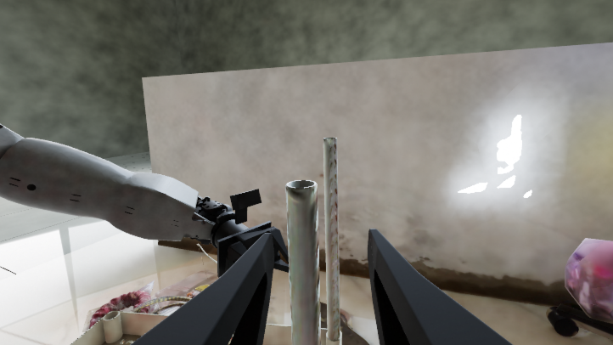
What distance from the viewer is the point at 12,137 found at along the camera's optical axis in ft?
1.446

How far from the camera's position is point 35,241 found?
1.422m

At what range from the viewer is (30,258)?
1.262 meters

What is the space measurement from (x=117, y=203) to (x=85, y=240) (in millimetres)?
1223

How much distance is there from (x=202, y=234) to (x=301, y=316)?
1.427 ft

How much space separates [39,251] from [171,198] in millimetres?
1291

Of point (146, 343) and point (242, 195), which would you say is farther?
point (242, 195)

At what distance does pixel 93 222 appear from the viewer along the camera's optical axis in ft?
5.371

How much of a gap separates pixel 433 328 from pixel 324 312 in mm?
868

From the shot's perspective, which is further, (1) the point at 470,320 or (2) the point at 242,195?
(2) the point at 242,195

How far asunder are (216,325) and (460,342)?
0.160 feet

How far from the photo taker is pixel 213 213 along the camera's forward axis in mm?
548

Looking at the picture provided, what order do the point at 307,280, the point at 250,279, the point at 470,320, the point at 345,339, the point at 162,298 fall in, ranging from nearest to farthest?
the point at 470,320 → the point at 250,279 → the point at 307,280 → the point at 162,298 → the point at 345,339

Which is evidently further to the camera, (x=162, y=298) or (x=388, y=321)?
(x=162, y=298)

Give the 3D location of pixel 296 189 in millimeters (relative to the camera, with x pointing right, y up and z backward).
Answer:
(-4, -6, -126)

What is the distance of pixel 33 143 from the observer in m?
0.442

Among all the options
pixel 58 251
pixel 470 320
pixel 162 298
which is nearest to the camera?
pixel 470 320

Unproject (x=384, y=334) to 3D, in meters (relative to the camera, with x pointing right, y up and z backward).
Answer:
(0.025, -0.050, -0.092)

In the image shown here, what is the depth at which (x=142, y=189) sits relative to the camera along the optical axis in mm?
480

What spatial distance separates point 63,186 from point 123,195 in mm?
78

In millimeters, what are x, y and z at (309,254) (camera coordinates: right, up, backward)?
(2, -37, -134)

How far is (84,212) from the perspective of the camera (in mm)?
467

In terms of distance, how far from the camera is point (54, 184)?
0.435m
